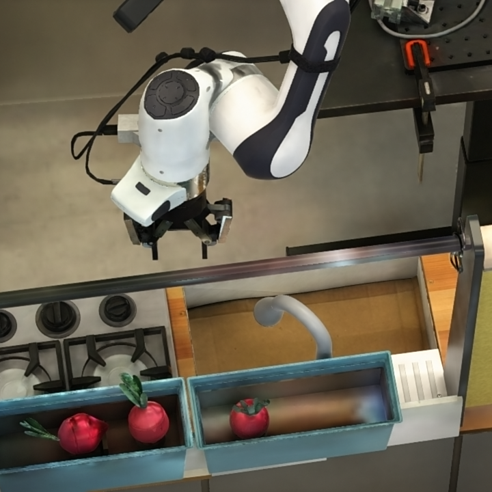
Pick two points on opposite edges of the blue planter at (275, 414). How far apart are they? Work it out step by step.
Real span ≈ 26.3 cm
Endpoints: (193, 426), (398, 398)
Span in the image = √((398 - 193)² + (426 - 398)²) = 207 px
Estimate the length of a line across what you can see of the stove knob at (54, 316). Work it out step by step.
Real span ≈ 4.4 cm
Endpoints: (41, 316), (74, 316)
Span in the image = 74 - 41 = 33 px
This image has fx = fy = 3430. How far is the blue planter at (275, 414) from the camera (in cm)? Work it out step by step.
Distance = focal length × real span / span in the image = 3430 × 26.3 / 207 = 435.8 cm
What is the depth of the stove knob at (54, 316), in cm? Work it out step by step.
Distance = focal length × real span / span in the image = 3430 × 4.4 / 33 = 457.3 cm
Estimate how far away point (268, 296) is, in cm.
468.5
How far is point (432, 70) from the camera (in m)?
4.592
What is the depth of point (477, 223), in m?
4.071
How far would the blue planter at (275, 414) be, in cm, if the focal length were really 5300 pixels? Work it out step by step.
Distance = focal length × real span / span in the image = 5300 × 26.3 / 207 = 673.4 cm
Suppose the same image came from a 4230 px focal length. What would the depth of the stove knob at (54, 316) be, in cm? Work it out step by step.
Distance = focal length × real span / span in the image = 4230 × 4.4 / 33 = 564.0 cm
